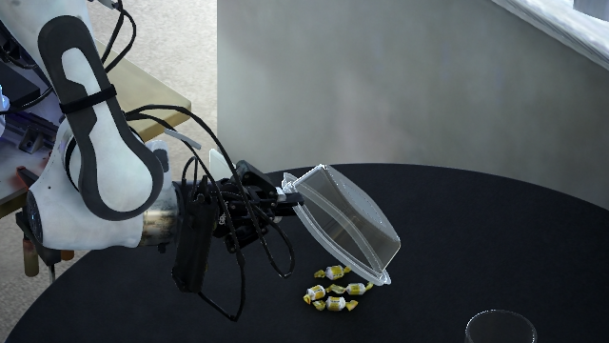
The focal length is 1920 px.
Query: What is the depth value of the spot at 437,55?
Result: 322 cm
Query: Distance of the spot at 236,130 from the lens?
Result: 382 cm
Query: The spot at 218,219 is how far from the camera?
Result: 243 cm
